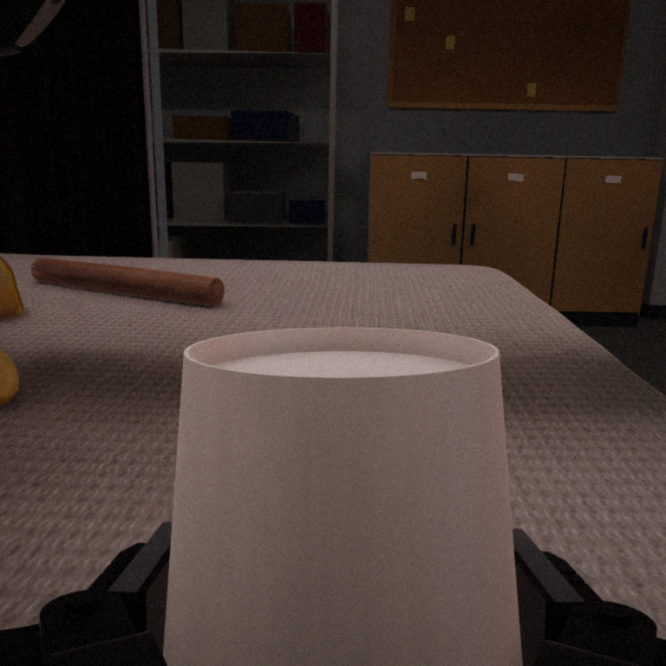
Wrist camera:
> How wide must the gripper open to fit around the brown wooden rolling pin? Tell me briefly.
Best guess: 0.027 m.
